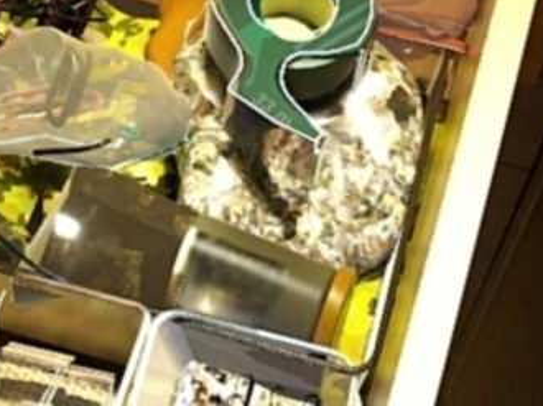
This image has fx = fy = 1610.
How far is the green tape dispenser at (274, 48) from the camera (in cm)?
58.5
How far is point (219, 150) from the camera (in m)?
0.583
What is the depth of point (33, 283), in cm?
55.2
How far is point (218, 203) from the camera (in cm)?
57.5
